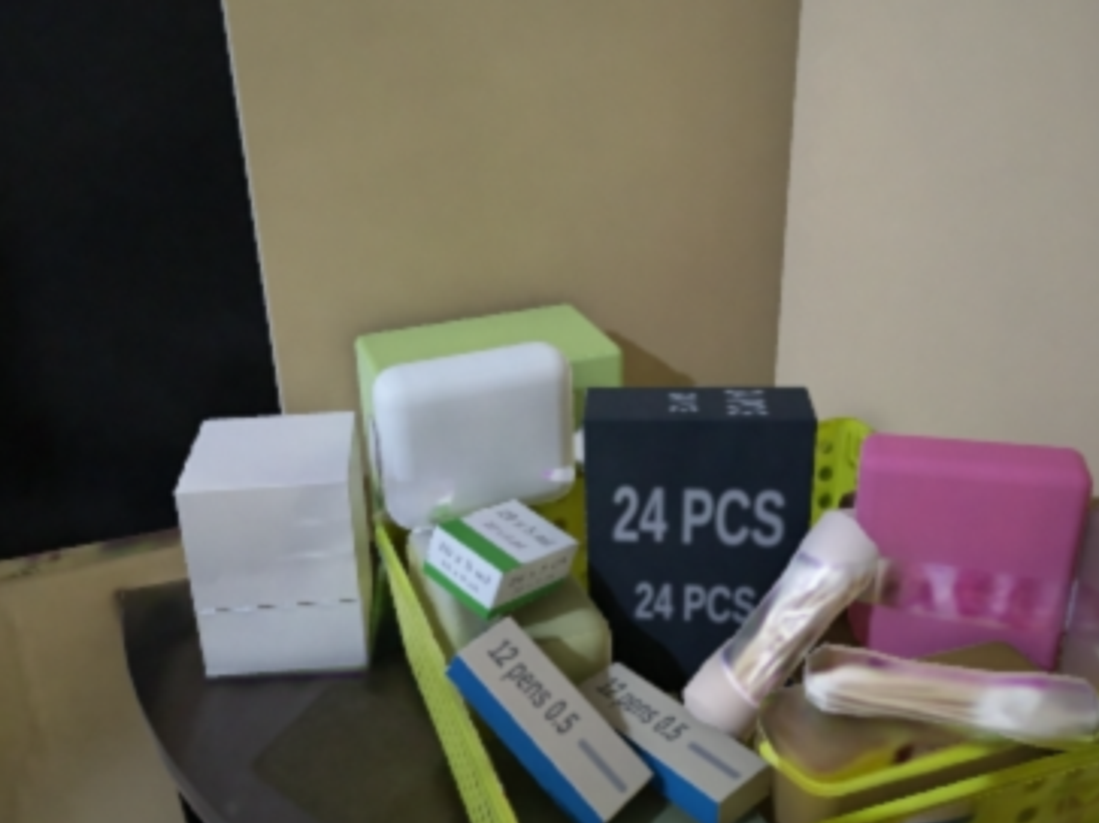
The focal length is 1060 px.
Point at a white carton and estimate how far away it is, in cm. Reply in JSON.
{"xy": [292, 479], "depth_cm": 46.9}
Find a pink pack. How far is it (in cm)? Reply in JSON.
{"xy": [933, 534], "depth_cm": 38.0}
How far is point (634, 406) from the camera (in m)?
0.407
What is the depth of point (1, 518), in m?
0.565
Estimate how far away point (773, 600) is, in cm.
39.2
